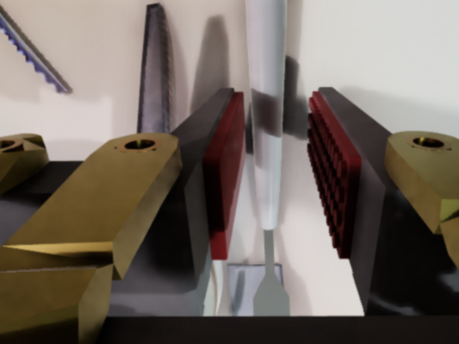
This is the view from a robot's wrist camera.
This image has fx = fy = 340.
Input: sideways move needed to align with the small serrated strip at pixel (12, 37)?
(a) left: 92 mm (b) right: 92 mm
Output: a
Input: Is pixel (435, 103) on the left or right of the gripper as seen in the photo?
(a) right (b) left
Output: a
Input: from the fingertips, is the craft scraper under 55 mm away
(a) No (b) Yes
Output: b
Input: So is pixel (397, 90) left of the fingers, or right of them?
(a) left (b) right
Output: b
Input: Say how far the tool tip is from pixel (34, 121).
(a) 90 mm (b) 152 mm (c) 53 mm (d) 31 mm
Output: a
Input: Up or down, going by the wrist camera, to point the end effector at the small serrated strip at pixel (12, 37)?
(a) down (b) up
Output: b
